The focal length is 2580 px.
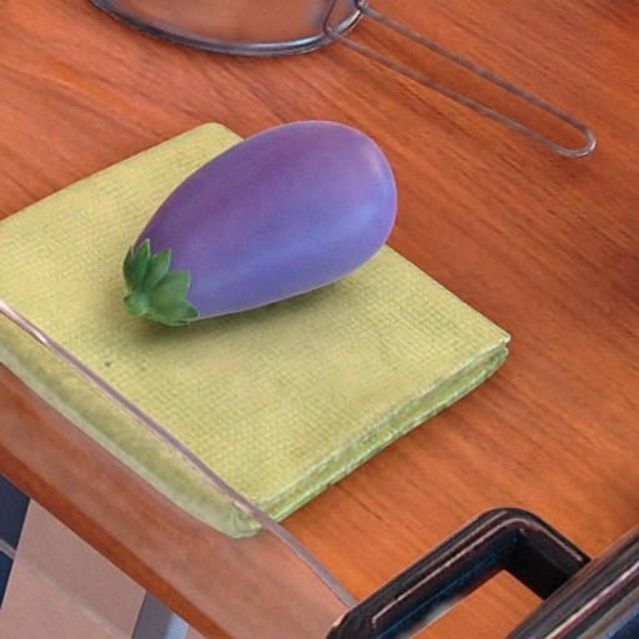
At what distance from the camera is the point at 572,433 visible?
627 millimetres

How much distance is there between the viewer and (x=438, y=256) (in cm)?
66.5

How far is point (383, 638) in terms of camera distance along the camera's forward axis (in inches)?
19.93

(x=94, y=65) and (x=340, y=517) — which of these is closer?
(x=340, y=517)

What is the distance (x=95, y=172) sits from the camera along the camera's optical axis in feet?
2.145

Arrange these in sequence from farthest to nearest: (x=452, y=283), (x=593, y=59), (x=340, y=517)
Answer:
(x=593, y=59), (x=452, y=283), (x=340, y=517)

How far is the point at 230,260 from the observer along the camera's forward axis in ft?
1.943

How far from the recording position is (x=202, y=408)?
58.7cm

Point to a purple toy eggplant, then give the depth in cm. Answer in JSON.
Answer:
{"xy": [175, 272], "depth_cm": 58.7}

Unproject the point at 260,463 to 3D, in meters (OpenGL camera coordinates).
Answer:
(-0.013, -0.032, -0.578)

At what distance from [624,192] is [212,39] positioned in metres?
0.121

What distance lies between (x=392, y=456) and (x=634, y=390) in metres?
0.076

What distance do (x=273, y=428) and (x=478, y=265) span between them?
102 millimetres

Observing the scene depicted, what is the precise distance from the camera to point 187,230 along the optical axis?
0.591 m

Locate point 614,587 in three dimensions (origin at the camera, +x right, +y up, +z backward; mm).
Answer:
(60, -54, -524)

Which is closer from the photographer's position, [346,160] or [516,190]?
[346,160]

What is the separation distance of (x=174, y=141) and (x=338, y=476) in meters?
0.113

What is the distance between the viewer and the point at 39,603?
150.9 cm
